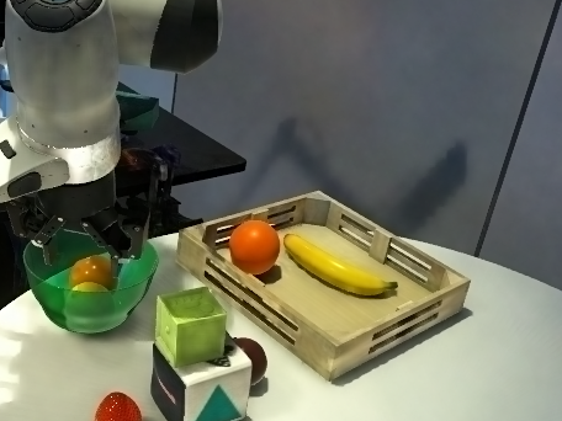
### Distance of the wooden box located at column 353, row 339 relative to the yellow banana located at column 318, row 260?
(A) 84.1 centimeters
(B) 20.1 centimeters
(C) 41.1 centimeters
(B) 20.1 centimeters

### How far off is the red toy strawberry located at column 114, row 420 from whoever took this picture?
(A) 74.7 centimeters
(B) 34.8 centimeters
(A) 74.7 centimeters

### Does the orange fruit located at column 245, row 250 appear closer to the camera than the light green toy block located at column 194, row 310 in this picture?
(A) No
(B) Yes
(A) No

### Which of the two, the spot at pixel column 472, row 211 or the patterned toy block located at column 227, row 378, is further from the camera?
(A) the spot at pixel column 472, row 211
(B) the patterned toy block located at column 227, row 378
(A) the spot at pixel column 472, row 211

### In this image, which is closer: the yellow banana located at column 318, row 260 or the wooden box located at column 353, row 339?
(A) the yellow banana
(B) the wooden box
(B) the wooden box

